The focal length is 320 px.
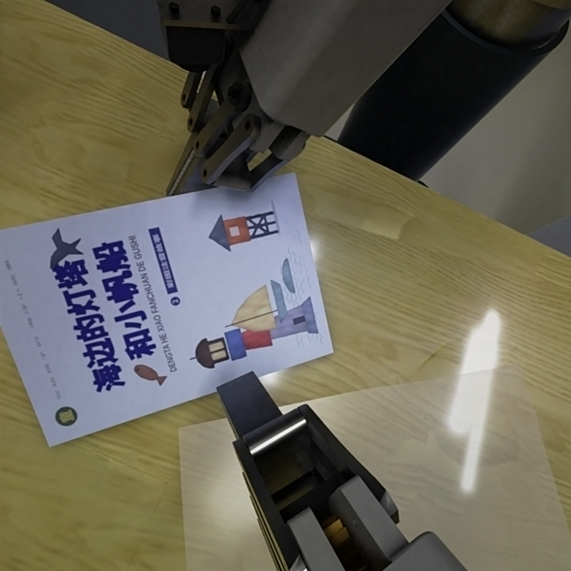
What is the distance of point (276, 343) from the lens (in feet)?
0.81

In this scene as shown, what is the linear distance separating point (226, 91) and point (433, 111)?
0.28m

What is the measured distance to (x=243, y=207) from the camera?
0.23 metres

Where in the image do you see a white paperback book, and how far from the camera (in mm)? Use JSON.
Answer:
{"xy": [97, 364], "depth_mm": 217}

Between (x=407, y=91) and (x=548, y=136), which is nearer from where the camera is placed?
(x=407, y=91)

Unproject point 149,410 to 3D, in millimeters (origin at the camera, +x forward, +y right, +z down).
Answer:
(229, -98, 90)

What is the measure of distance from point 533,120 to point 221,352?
5.972 ft

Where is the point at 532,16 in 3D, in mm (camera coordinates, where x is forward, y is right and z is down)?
(260, 202, -220)

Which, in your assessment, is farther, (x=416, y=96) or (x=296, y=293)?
(x=416, y=96)

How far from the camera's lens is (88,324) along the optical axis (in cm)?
21.3

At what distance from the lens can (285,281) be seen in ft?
0.80

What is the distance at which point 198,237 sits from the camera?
8.81 inches

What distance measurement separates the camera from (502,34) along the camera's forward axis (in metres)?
0.28

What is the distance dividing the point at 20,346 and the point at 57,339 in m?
0.02

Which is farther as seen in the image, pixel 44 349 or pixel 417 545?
pixel 44 349

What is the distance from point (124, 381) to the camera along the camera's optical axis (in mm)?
222

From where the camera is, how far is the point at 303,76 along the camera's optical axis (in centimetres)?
12.2

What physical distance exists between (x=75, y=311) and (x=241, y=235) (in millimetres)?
121
